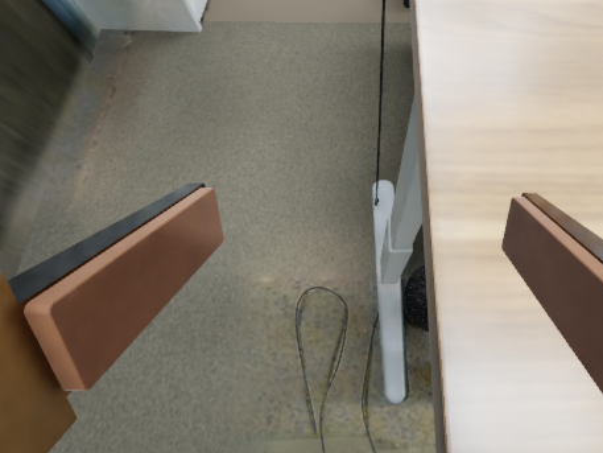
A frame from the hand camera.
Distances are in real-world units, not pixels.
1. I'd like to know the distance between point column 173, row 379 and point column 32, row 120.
Approximately 94.5 cm
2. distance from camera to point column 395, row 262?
Approximately 70.9 cm
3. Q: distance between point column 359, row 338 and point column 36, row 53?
Approximately 138.7 cm
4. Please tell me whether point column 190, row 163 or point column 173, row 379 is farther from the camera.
Point column 190, row 163
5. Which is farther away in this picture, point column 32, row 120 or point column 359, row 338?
Point column 32, row 120
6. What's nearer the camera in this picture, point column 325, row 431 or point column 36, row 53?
Point column 325, row 431
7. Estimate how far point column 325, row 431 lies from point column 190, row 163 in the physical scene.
Approximately 95.8 cm
